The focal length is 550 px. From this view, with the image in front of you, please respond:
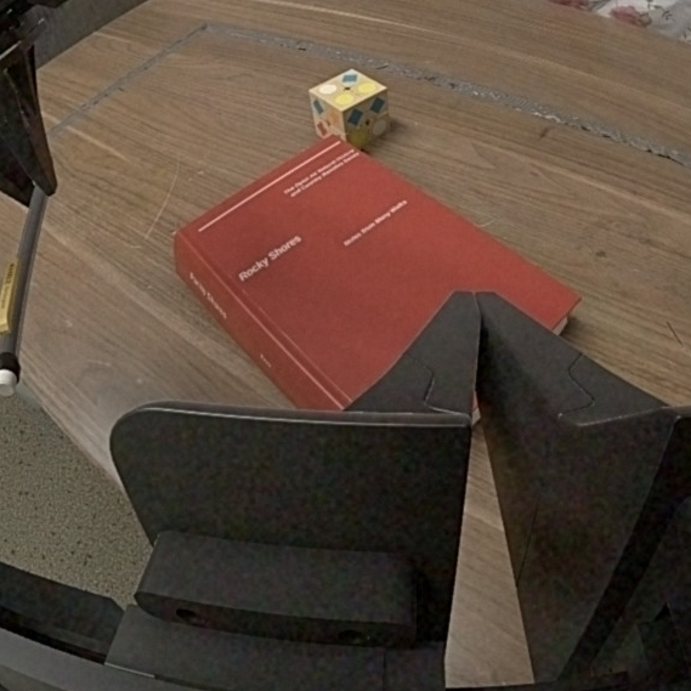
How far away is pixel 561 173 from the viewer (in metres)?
0.413

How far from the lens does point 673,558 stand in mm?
39

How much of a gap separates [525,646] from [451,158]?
0.371 m

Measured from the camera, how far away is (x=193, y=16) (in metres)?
0.677

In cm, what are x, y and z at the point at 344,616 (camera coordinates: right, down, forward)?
(-0.1, 2.1, 4.0)

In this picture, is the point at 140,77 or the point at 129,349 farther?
the point at 140,77

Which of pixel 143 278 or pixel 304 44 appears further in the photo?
pixel 304 44

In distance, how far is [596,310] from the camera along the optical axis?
1.119 feet

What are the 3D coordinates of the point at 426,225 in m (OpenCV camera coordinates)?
(0.053, -0.079, 0.351)

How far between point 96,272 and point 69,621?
16.52 inches

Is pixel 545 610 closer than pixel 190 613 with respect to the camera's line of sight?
No

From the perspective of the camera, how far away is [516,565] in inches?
3.09

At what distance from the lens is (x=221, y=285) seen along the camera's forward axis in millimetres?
348

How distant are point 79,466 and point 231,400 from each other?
3.762 ft

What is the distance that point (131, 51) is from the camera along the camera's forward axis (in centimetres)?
64.1

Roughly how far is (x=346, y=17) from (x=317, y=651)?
71.7cm

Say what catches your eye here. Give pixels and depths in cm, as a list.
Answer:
- puzzle cube (363, 120): 43.5 cm
- mechanical pencil (20, 275): 18.7 cm

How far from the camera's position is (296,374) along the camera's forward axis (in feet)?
1.018
